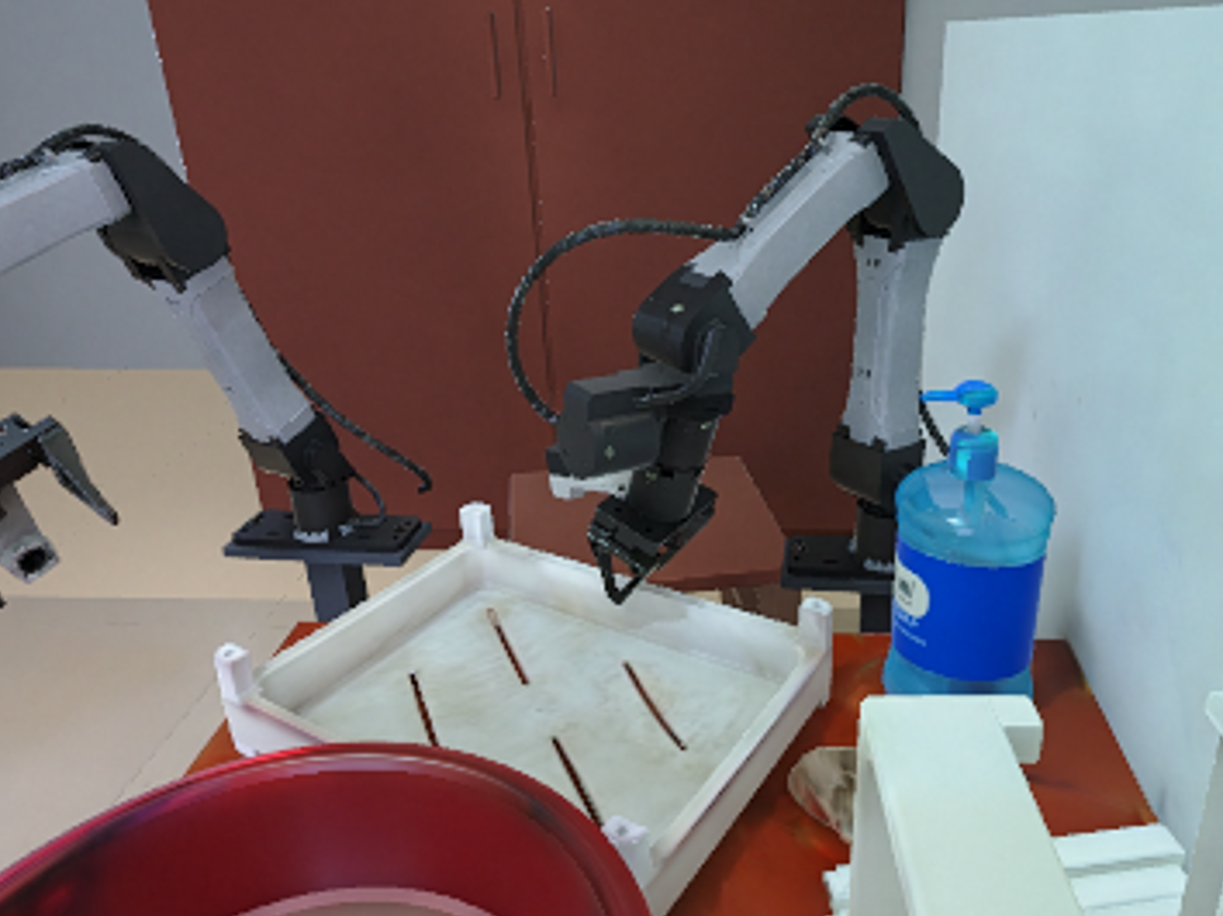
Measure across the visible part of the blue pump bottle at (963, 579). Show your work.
True size ≈ 10.9 cm
Opposite edges: (894, 575), (1043, 584)
Size in pixels = sqrt((1043 - 894)^2 + (584 - 575)^2) = 149 px
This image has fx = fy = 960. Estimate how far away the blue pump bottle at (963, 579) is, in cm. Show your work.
Distance = focal length * true size / size in pixels = 960 * 10.9 / 149 = 70.2 cm
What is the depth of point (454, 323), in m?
1.838
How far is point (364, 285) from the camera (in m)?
1.818
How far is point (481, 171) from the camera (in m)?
1.724
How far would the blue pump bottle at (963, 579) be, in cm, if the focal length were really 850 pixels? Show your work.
Distance = focal length * true size / size in pixels = 850 * 10.9 / 149 = 62.2 cm
